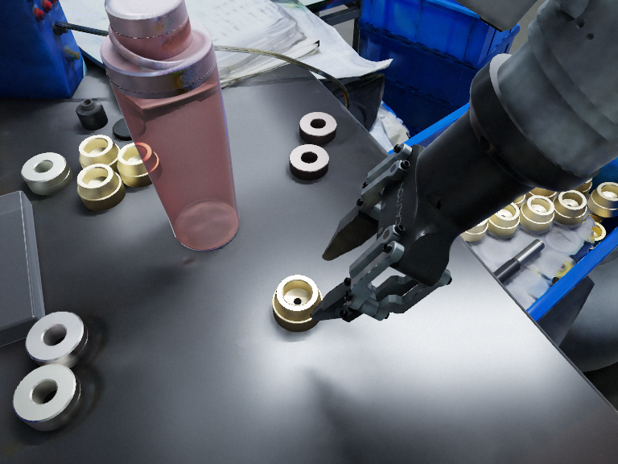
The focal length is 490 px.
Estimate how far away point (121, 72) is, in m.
0.286
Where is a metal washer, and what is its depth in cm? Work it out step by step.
Position in the image: (305, 132)
Opposite edges: (299, 128), (336, 128)
Size in pixels = 336 − 299 = 37 px
Physical size ≈ 3.9 cm
Depth = focal length × physical size ÷ size in pixels = 490 × 3.9 ÷ 37 = 51.6 cm
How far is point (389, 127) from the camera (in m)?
0.851
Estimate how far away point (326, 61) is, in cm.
88.7
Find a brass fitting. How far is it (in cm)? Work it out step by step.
Position in the image: (308, 297)
Opposite edges: (297, 274), (297, 331)
Size in pixels = 331 − 274 = 57 px
Physical size ≈ 4.4 cm
Depth = focal length × physical size ÷ size in pixels = 490 × 4.4 ÷ 57 = 37.8 cm
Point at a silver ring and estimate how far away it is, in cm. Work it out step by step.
Position in the image: (66, 353)
Opposite edges: (38, 320), (79, 361)
Size in pixels = √((79 − 38)² + (361 − 320)²) = 58 px
Physical size ≈ 4.4 cm
Depth = focal length × physical size ÷ size in pixels = 490 × 4.4 ÷ 58 = 37.2 cm
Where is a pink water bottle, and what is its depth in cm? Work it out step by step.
Position in the image: (187, 130)
Opposite edges: (132, 141), (227, 124)
Size in pixels = √((227 − 132)² + (141 − 124)²) = 97 px
Physical size ≈ 6.6 cm
Depth = focal length × physical size ÷ size in pixels = 490 × 6.6 ÷ 97 = 33.3 cm
